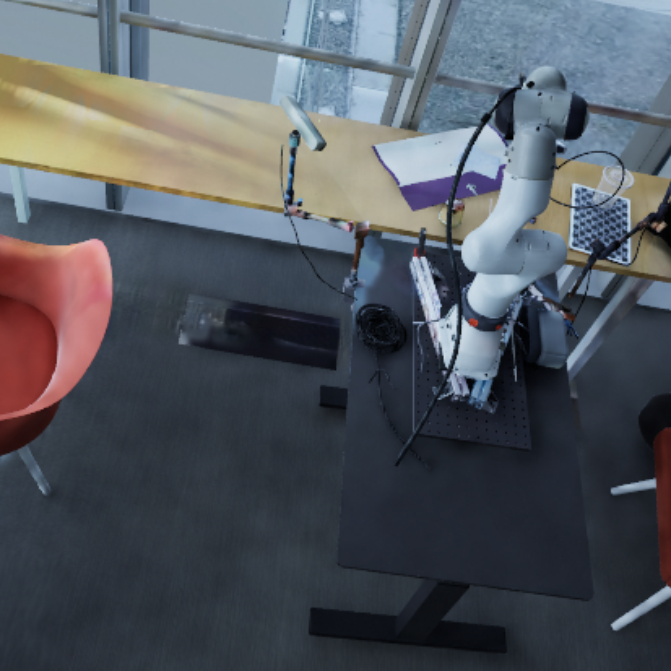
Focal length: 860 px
> how far is it the grey rounded box at (536, 343) to the purple folder at (421, 169)
Answer in m. Just the number.
0.74
> Need depth of the black cable at (377, 345) from the camera. Answer in m. Just the number.
2.28
> Give me the depth of the purple folder at (421, 169). Answer in m. Just the number.
2.73
> Please verify whether the lens is less than 1 m from the spot at (434, 78). (yes/no)
no
